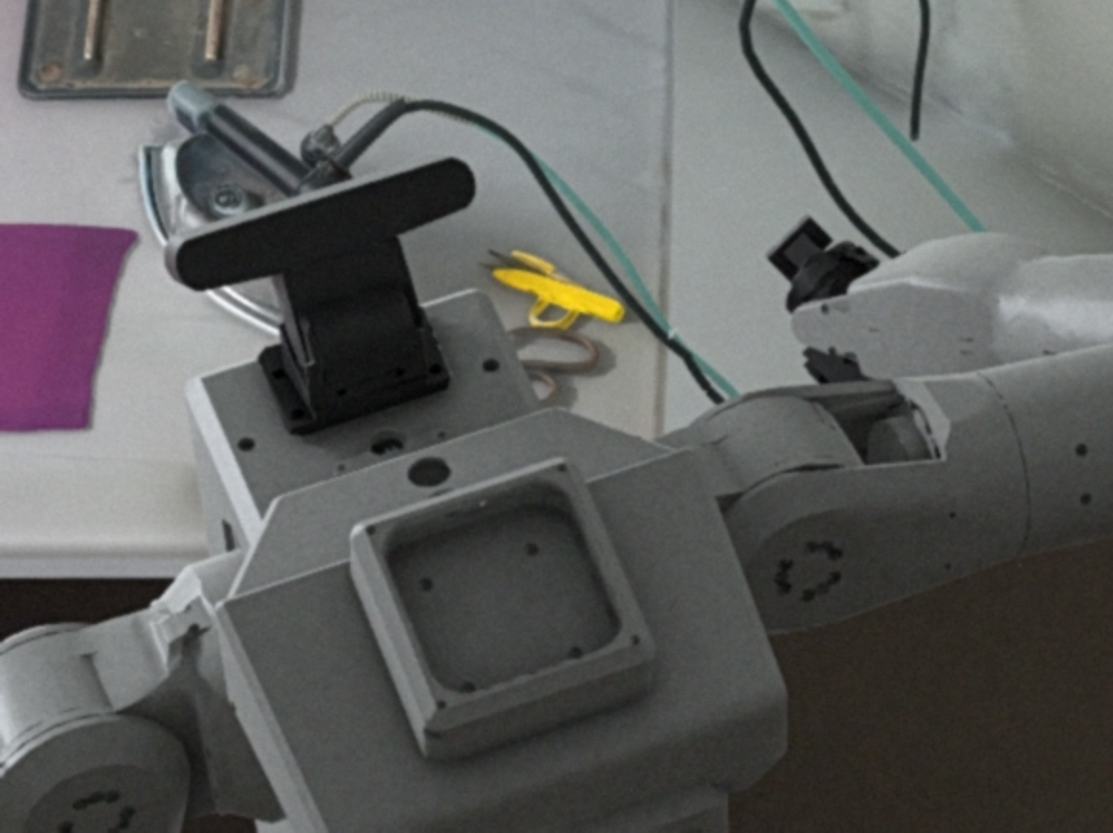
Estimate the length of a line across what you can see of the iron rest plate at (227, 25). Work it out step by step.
Physical size ≈ 21.9 cm
Edge pixels: (22, 27), (289, 27)
Size in pixels = 289 − 22 = 267 px
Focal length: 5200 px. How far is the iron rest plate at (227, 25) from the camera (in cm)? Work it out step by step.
Distance from the camera = focal length × physical size / size in pixels = 5200 × 21.9 / 267 = 426.5 cm
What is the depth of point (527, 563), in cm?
276.6
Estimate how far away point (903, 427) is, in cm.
305.2
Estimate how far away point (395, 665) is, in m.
2.71
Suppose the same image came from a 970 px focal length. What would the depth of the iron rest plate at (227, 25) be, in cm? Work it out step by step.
Distance from the camera = focal length × physical size / size in pixels = 970 × 21.9 / 267 = 79.6 cm
